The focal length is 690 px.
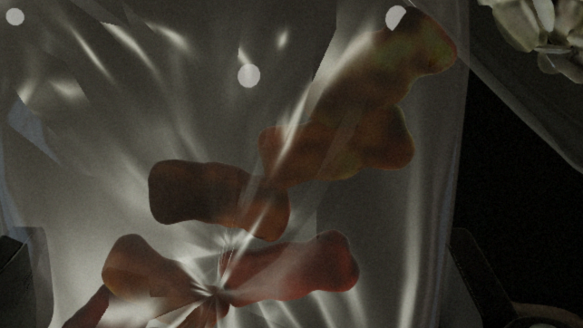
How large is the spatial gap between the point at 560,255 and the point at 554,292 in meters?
0.017

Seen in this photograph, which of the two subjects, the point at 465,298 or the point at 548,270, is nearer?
the point at 465,298

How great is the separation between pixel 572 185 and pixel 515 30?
7.6 centimetres

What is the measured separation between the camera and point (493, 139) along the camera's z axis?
0.856ft

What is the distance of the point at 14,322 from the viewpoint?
0.412ft

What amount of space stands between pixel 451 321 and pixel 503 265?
0.535 ft

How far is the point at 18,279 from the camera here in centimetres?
12.7

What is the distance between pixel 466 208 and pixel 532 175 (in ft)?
0.092

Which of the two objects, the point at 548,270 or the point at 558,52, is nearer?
the point at 558,52

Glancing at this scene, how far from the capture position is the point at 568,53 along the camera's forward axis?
9.40 inches

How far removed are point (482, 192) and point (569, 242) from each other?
4.2 centimetres

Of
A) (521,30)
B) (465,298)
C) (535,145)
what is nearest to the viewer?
(465,298)

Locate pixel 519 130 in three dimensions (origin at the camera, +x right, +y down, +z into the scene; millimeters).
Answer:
(86, -13, 259)

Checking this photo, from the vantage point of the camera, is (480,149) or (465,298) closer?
(465,298)

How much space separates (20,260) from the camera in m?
0.128

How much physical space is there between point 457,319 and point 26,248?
0.266 ft

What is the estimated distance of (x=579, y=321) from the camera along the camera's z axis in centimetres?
11.2

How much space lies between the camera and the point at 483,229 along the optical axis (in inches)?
10.77

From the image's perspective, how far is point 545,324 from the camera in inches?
3.94

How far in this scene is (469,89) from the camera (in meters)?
0.255

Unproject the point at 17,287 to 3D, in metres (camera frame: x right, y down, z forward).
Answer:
(-0.050, 0.023, 0.126)

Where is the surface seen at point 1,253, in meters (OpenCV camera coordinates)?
(-0.054, 0.017, 0.128)

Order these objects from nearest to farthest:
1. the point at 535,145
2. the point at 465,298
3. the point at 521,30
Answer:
the point at 465,298
the point at 521,30
the point at 535,145
